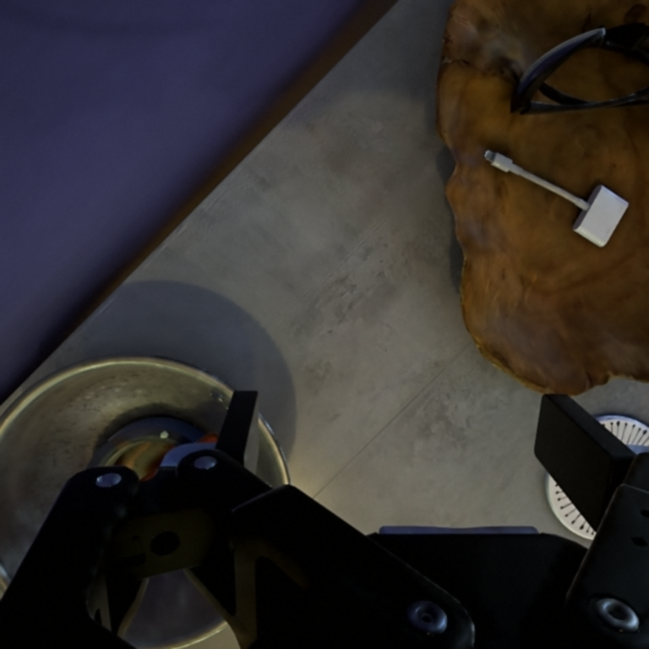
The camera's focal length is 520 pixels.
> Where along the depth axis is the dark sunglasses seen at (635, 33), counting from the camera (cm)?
About 33.3 cm
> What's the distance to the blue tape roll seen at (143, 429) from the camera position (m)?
About 0.373 m
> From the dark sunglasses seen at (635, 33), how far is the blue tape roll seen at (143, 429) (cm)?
About 42.3 cm
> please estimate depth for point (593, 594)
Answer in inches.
About 2.8 in
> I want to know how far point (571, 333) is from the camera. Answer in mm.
About 386 mm
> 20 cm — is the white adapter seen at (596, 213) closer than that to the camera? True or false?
False
